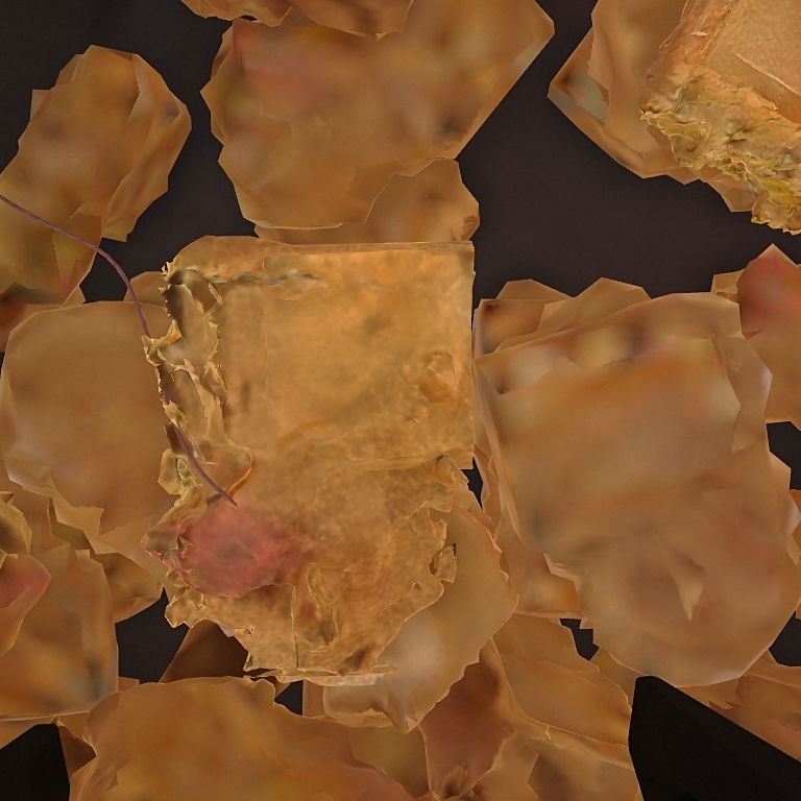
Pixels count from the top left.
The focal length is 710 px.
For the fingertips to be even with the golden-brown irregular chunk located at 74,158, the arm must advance 12.3 cm.
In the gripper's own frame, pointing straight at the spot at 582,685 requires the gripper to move down.
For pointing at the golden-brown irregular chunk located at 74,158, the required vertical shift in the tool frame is up.
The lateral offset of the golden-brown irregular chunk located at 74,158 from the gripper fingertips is 7.3 cm to the left.
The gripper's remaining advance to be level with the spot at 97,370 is 8.7 cm.
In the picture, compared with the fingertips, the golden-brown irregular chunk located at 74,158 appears higher.
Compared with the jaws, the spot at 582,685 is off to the right.
